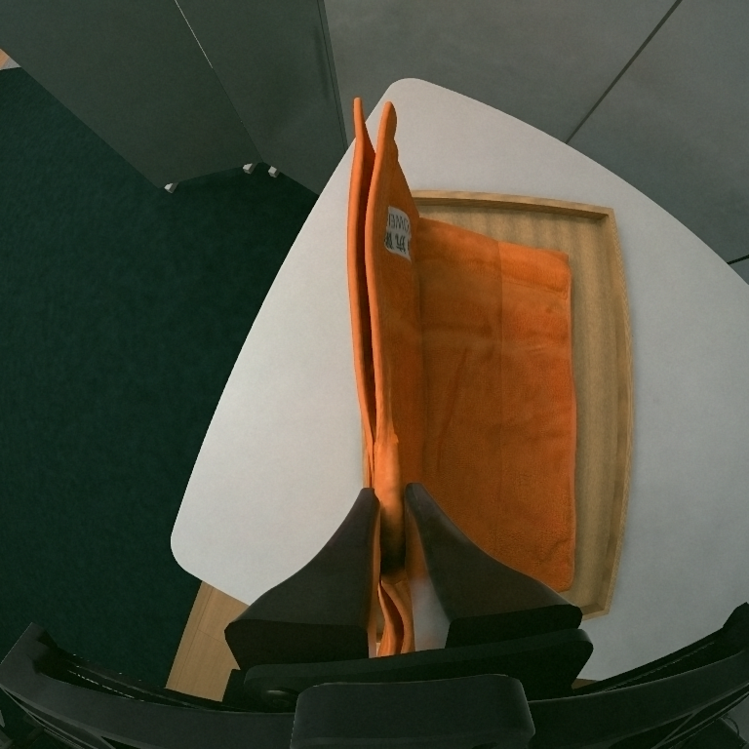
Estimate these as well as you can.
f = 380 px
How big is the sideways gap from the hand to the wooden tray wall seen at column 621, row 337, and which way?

Right 9.2in

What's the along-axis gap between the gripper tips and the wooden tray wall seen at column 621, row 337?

8.3in

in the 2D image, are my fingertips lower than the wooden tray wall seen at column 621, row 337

Yes

